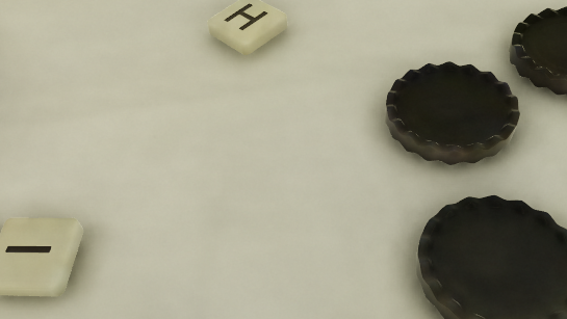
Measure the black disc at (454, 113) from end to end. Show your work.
Real size ≈ 3.2 cm
Endpoints: (386, 103), (518, 123)
Size in pixels = √((518 - 386)² + (123 - 103)²) = 134 px
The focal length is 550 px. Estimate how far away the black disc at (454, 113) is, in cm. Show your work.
Distance from the camera = focal length · real size / size in pixels = 550 · 3.2 / 134 = 13.1 cm
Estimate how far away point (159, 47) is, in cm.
17.8
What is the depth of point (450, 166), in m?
0.135
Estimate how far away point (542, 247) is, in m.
0.113
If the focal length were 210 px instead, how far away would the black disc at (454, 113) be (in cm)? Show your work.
Distance from the camera = focal length · real size / size in pixels = 210 · 3.2 / 134 = 5.0 cm
